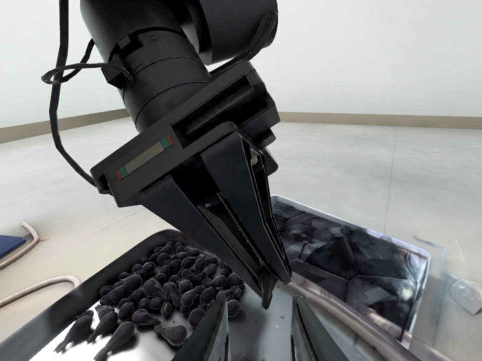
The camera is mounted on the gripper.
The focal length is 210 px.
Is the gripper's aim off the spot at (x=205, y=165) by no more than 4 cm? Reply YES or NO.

NO

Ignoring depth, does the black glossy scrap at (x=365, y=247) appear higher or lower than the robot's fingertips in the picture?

higher

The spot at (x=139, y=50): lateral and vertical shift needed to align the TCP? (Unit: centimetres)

6.4 cm to the left, 11.1 cm up

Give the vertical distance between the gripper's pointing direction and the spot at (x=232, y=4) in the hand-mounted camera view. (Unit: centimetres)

15.0 cm up

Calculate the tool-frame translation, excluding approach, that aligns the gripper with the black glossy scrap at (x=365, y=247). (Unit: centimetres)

21.5 cm to the right, 18.0 cm down

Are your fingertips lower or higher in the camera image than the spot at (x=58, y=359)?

higher

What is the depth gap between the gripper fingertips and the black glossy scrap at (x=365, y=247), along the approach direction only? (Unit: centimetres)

30.3 cm

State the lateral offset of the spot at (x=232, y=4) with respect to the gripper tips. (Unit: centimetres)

1.8 cm to the left

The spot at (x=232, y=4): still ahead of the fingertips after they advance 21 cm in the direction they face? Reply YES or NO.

NO

